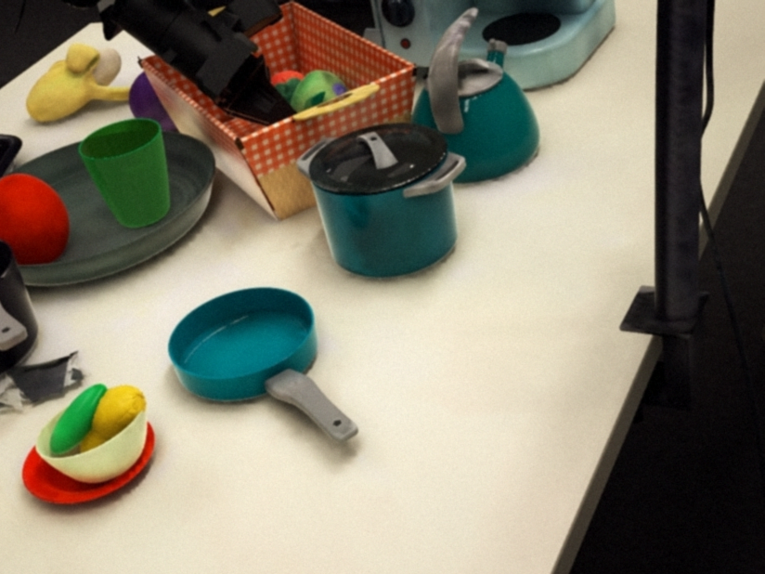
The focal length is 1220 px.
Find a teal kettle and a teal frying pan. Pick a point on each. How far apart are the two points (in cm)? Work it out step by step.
Teal kettle: at (506, 145), depth ~ 107.0 cm
Teal frying pan: at (284, 336), depth ~ 94.9 cm
Offset across the image ~ 25.3 cm
Depth offset = 107.0 - 94.9 = 12.1 cm
Total distance = sqrt(offset across the image**2 + depth offset**2) = sqrt(25.3**2 + 12.1**2) = 28.0 cm
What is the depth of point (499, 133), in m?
1.066
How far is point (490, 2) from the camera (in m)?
1.279
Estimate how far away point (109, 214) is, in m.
1.180
